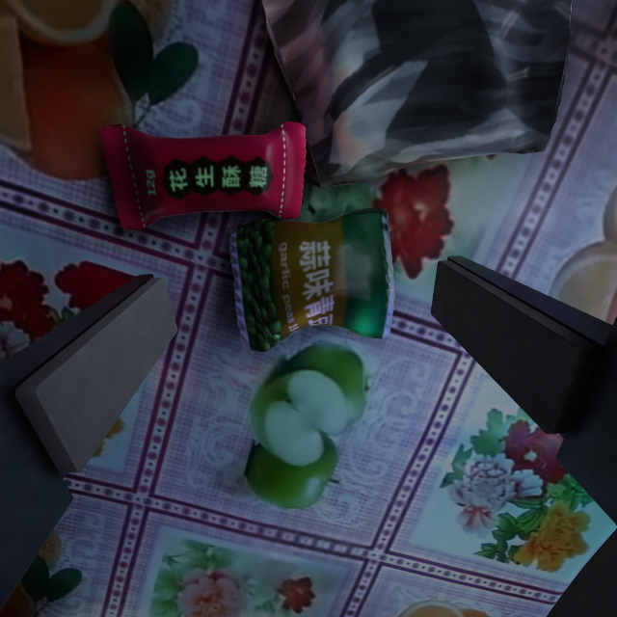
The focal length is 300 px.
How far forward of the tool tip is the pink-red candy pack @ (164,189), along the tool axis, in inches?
1.3 in
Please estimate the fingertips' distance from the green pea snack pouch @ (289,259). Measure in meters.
0.023 m
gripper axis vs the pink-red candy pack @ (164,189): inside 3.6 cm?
Nope
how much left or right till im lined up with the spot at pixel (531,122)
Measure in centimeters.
Right: 7.7 cm
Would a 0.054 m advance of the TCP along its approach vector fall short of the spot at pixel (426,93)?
Nope
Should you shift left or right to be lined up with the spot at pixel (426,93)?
Right
